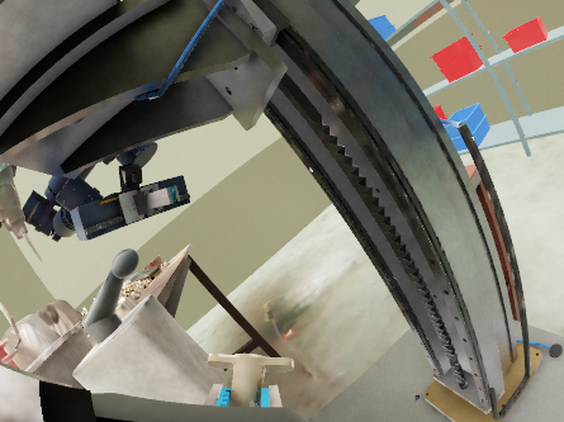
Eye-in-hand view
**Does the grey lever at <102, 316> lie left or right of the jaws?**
Left

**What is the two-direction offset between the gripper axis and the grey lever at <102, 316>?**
Left by 12.6 cm / up by 1.2 cm

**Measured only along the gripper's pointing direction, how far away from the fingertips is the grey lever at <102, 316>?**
9.4 cm

